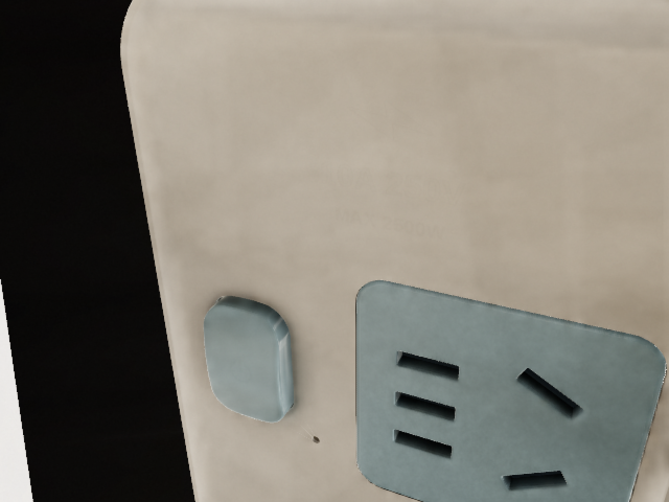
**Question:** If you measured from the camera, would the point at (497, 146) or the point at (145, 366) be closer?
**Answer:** the point at (497, 146)

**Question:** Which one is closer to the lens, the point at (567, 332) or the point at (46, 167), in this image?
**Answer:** the point at (567, 332)

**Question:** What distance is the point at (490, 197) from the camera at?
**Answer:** roughly 6.8 cm

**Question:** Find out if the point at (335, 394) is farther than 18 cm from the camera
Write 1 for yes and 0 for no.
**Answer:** 0

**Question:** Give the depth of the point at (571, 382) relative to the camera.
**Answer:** roughly 7.4 cm

